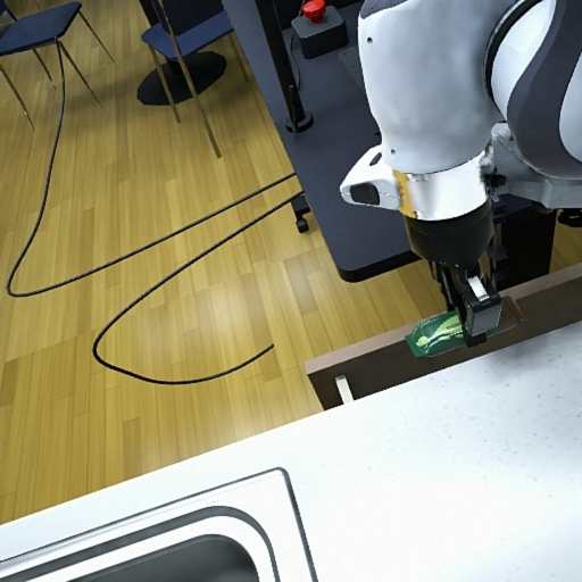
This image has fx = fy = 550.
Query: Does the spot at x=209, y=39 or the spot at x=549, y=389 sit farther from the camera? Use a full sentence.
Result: Ranking the spot at x=209, y=39 and the spot at x=549, y=389 by depth, the farther comes out as the spot at x=209, y=39.
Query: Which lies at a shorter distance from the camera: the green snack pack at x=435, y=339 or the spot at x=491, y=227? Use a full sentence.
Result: Of the green snack pack at x=435, y=339 and the spot at x=491, y=227, the one in front from the camera's view is the spot at x=491, y=227.
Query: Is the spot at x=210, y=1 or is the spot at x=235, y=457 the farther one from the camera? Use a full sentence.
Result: Between the spot at x=210, y=1 and the spot at x=235, y=457, the object deeper in the scene is the spot at x=210, y=1.
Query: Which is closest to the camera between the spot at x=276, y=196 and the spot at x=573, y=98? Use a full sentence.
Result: The nearer to the camera, of the spot at x=276, y=196 and the spot at x=573, y=98, is the spot at x=573, y=98.
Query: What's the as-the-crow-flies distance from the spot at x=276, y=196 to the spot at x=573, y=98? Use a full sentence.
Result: The 3D distance between the spot at x=276, y=196 and the spot at x=573, y=98 comes to 1931 millimeters.
